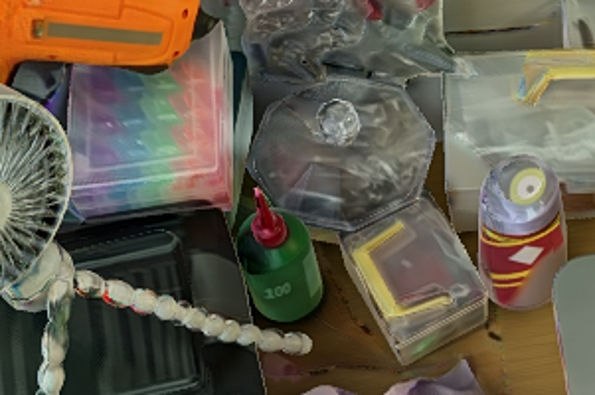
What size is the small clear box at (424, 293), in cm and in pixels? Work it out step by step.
Actual size ~ 9.0 cm
Edge pixels: (383, 219), (450, 339)
Size in the image = sqrt((450 - 383)**2 + (339 - 219)**2) = 137 px
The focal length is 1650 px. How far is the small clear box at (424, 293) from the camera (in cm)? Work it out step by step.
Distance from the camera = focal length * actual size / size in the image = 1650 * 9.0 / 137 = 108.4 cm
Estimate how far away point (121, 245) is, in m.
1.010
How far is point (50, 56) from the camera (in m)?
0.986
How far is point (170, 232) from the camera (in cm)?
102.5
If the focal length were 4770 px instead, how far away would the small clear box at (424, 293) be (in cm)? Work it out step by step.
Distance from the camera = focal length * actual size / size in the image = 4770 * 9.0 / 137 = 313.4 cm
